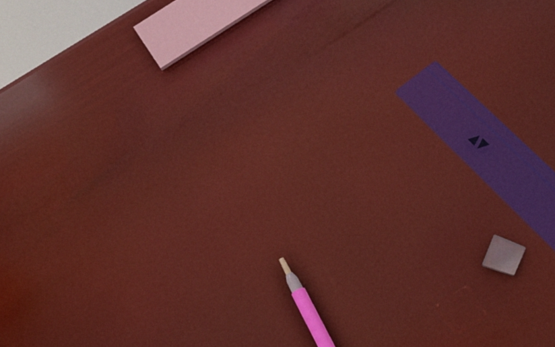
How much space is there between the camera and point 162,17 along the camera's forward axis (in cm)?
47.9

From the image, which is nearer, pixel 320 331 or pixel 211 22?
pixel 320 331

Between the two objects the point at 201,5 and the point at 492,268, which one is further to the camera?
the point at 201,5

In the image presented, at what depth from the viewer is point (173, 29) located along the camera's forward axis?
47.4 cm

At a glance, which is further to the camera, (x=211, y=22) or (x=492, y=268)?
(x=211, y=22)

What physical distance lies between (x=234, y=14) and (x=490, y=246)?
0.195m

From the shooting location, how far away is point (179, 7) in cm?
48.0

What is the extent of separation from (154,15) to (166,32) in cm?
1.5

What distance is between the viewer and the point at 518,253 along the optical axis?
1.293 ft

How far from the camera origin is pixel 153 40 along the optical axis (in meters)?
0.473

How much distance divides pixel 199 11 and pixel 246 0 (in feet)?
0.092

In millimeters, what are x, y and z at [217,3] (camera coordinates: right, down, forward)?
(-35, -99, 477)

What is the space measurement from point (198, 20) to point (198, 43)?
0.62 inches

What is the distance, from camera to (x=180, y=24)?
1.559ft

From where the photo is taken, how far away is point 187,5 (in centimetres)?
48.0

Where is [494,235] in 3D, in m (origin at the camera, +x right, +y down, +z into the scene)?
(0.106, 0.030, 0.399)

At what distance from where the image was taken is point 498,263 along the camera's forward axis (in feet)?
1.288
